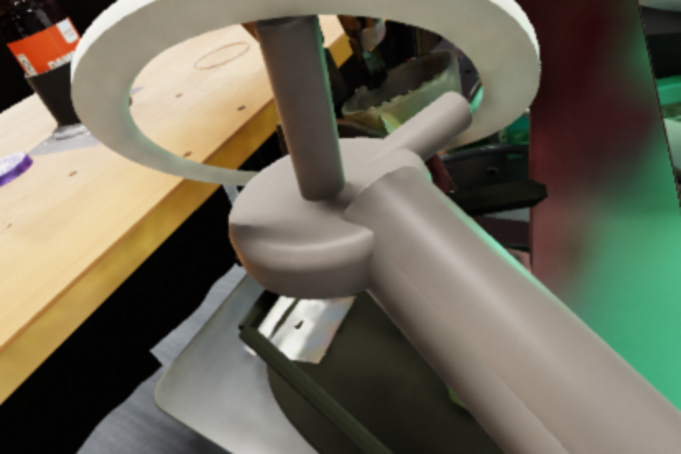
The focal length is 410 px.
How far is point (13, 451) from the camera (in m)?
1.079
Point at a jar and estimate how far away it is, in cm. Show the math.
Position in the image: (23, 30)
Endpoints: (6, 43), (64, 13)
Size in pixels = √((64 − 6)² + (43 − 13)²) = 65 px
Actual size ≈ 6.8 cm
Depth = focal length × actual size / size in pixels = 410 × 6.8 / 65 = 42.9 cm
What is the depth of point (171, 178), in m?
0.325
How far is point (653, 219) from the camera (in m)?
0.096
